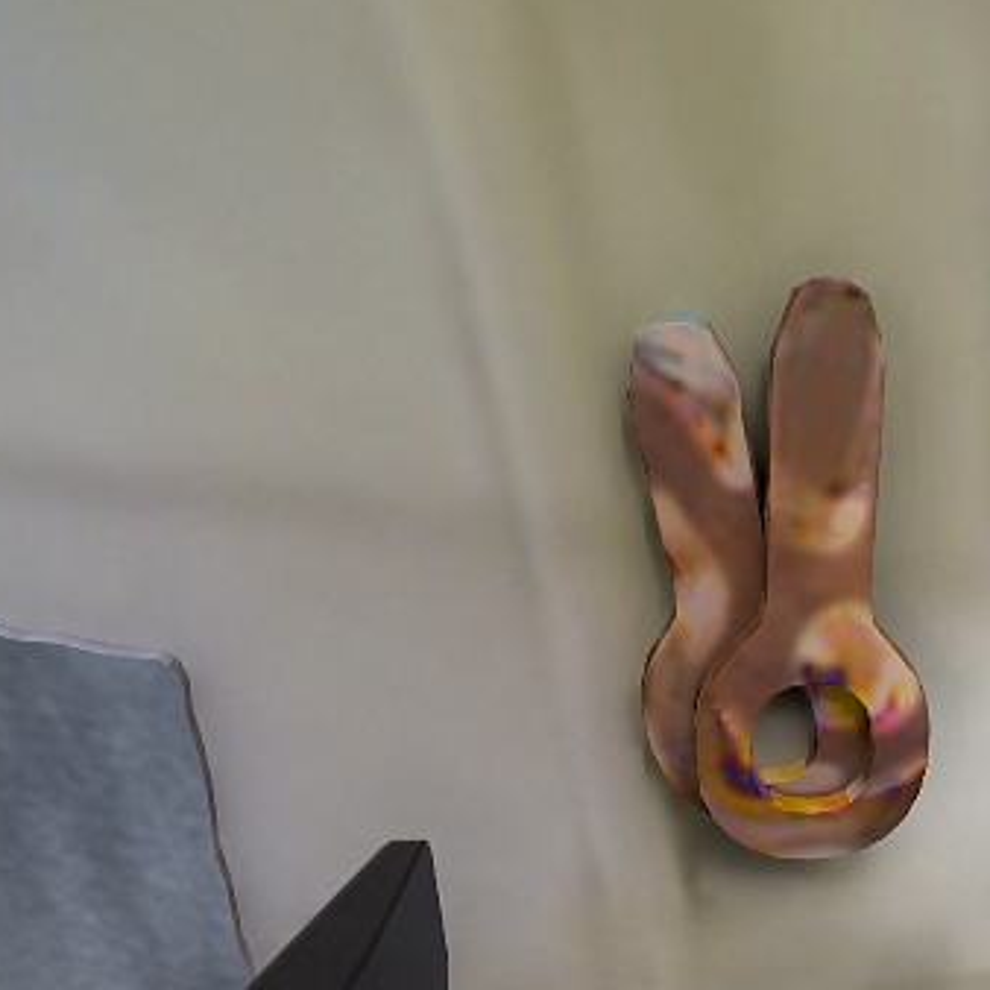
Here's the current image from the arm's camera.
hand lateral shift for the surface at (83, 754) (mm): left by 62
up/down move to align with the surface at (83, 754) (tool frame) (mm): down by 11
